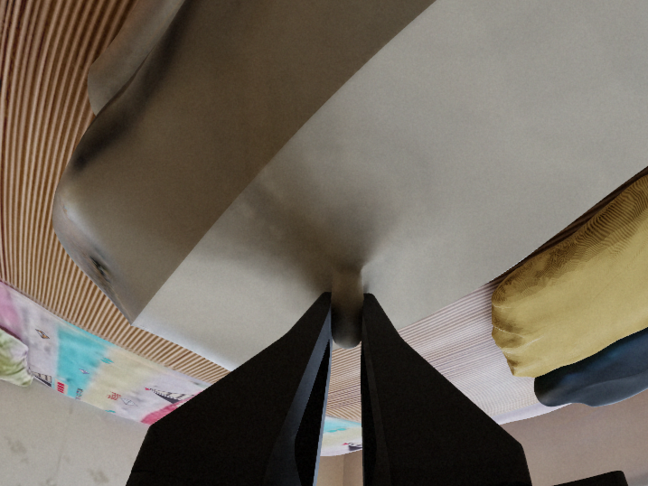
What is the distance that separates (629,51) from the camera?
0.060m

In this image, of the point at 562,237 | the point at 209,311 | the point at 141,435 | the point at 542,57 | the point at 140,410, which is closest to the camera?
the point at 542,57

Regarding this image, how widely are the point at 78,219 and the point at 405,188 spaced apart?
0.481 feet

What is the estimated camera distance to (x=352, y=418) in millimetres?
749

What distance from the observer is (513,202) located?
100mm

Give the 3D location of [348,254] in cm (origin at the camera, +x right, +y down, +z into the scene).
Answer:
(0.7, 0.3, 10.3)

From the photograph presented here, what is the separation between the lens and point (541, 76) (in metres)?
0.070

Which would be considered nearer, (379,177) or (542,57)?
(542,57)

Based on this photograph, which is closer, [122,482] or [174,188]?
[174,188]

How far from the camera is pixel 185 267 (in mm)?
122

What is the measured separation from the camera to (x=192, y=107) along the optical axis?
9.9 centimetres

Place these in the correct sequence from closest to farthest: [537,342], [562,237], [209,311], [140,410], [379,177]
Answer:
[379,177], [209,311], [562,237], [537,342], [140,410]

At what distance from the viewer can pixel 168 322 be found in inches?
6.55

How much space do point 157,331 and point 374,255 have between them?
12.9cm

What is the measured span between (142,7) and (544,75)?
16.1 cm

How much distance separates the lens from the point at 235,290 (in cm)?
13.3

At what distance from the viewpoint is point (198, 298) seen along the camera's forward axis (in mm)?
142

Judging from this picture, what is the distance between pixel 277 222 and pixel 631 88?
0.104 metres

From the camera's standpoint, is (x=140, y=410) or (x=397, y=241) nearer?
(x=397, y=241)

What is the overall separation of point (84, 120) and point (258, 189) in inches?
8.29

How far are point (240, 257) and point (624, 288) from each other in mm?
321

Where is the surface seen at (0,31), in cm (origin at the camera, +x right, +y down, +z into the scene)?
(-21.9, -14.1, 15.7)

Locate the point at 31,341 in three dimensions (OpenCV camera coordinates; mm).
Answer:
(-679, 229, 667)
